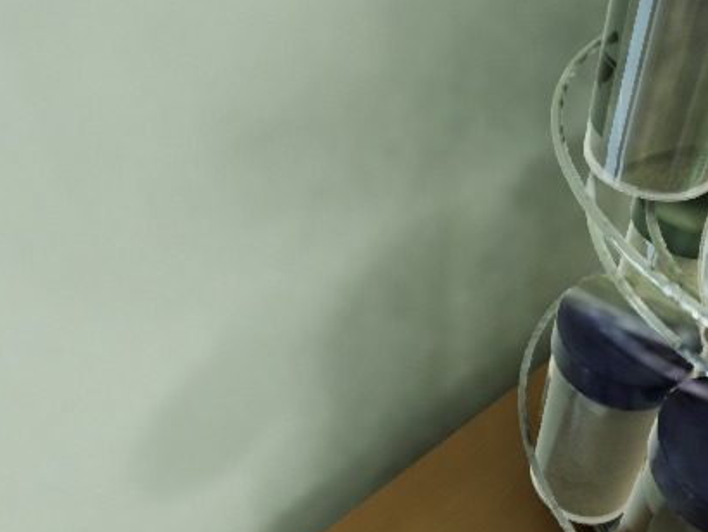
> Which of these is closer to the viewer: point x=76, y=185 or point x=546, y=99? Tell me briefly.
Point x=76, y=185, it seems.
> How far away from the viewer does point x=551, y=159 sit? Tell me briefly.
About 28.0 cm.
> What's the camera depth reading for point x=503, y=102? Tell me briefly.
Depth: 24.2 cm.
> What's the distance to point x=45, y=500 from the camera position? Tell me briefly.
I'd say 22.8 cm.
> How far apart, point to point, are point x=76, y=185 and point x=59, y=223? Tell me briefly.
Just about 1.1 cm.
> Can you tell how far point x=59, y=223 is from the camera? Tell me briefly.
Roughly 17.8 cm.
> Does point x=195, y=275 lie beyond 10 cm of the camera? Return a boolean.
true
